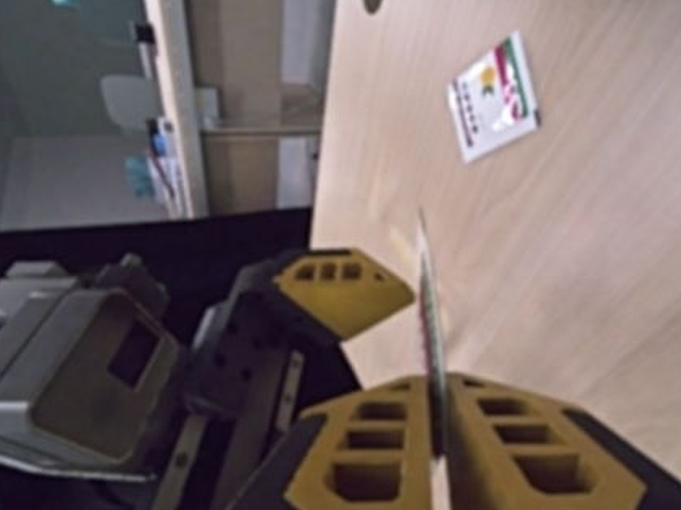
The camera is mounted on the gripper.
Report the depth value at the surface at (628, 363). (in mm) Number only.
208
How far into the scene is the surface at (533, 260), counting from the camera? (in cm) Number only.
26.2
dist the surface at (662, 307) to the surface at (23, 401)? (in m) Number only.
0.275
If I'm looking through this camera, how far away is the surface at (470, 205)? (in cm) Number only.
31.5
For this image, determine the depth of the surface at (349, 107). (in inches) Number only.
19.2
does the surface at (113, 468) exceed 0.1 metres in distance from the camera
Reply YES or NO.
YES.
